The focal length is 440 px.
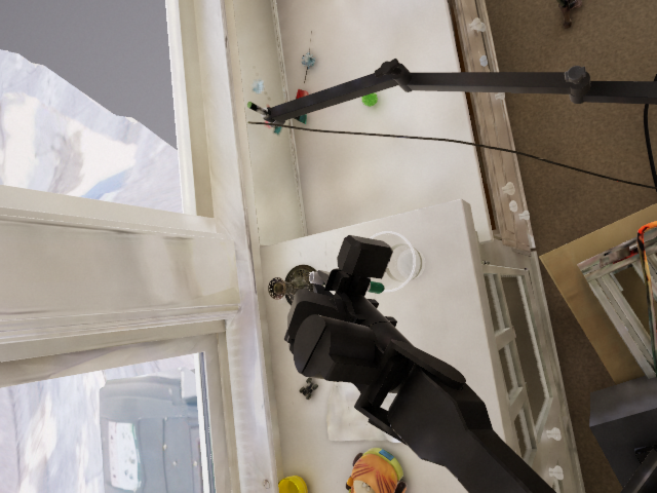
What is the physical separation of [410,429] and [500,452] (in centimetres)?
7.6

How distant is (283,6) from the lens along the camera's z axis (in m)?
1.25

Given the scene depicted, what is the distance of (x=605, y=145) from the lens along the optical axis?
1.56 m

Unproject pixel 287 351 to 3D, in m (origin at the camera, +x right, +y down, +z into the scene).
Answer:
(-0.083, 0.216, 0.905)

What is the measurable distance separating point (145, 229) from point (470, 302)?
1.833 ft

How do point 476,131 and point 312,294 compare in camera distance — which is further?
point 476,131

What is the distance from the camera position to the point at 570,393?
1.57 m

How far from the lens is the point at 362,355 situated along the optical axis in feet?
1.33

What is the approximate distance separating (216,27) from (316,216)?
1.614ft

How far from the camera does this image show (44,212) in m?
0.61

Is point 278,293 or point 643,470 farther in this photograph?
point 278,293

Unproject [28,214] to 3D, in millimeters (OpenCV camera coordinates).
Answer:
(-405, -44, 594)

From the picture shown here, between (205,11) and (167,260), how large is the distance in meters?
0.60

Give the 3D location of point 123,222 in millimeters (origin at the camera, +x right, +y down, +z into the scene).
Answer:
(-333, -39, 716)

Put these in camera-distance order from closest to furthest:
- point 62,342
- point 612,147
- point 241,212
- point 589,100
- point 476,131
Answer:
1. point 589,100
2. point 62,342
3. point 241,212
4. point 476,131
5. point 612,147

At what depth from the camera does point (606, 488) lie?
1502 mm

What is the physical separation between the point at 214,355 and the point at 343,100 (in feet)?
1.77

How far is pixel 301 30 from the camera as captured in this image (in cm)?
121.0

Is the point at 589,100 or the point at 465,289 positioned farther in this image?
the point at 465,289

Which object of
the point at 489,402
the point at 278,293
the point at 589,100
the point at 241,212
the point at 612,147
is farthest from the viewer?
the point at 612,147

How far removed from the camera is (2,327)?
0.53m

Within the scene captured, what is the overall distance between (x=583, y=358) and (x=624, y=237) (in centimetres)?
93.2

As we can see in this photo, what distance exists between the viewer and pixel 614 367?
0.80 meters
